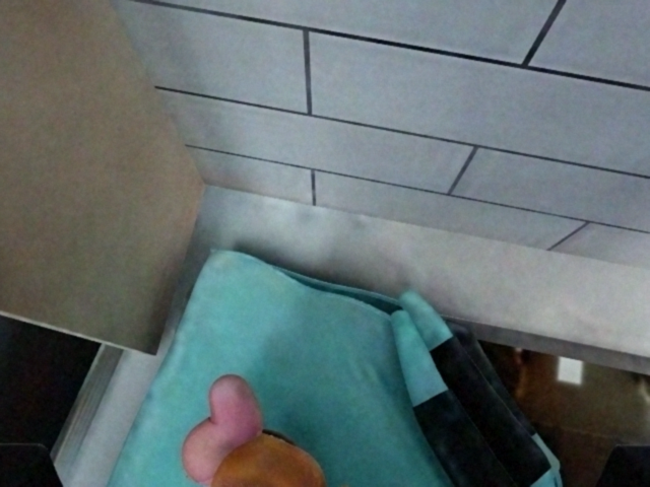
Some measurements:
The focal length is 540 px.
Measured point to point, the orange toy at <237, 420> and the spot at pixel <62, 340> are 19.2cm apart.
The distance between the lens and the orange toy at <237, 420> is 14.2cm.
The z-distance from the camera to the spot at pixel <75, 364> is 31.3cm.
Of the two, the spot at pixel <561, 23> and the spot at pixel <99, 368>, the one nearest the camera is the spot at pixel <561, 23>.
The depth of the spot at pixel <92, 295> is 14.8cm.
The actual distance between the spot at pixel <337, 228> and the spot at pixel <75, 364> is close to 19.1cm.
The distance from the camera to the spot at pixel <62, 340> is 29.2cm.
